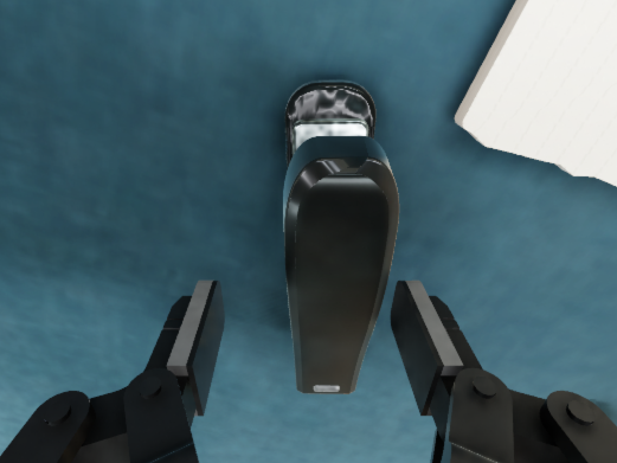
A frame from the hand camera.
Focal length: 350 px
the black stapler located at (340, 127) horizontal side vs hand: right
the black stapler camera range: 11.9 centimetres
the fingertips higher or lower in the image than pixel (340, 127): lower
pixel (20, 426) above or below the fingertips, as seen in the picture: below
